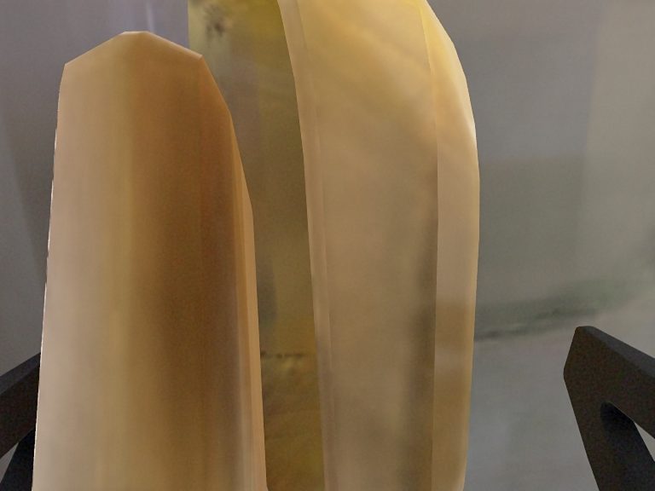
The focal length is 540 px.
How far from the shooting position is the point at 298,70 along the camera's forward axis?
6.7 centimetres

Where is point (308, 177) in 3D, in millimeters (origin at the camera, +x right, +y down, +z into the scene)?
(-3, -9, 71)

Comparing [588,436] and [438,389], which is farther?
[588,436]

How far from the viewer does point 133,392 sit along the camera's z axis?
6.6 cm

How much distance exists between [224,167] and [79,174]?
21mm

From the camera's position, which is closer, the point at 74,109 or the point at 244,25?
the point at 74,109

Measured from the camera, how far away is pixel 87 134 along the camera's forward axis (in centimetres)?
7.7

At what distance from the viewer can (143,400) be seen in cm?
6.6

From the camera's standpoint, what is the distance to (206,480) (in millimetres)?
66

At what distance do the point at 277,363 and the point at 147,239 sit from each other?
11.5 cm

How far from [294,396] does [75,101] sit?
11.8 cm

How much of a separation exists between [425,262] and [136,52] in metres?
0.053

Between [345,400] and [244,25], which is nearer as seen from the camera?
[345,400]

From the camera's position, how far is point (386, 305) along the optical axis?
74mm

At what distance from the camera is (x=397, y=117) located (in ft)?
0.218

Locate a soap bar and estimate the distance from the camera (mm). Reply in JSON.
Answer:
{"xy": [159, 409], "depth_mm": 66}

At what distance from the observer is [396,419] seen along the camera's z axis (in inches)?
3.13

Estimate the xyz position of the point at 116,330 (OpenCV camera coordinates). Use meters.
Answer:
(-0.026, 0.011, 0.068)
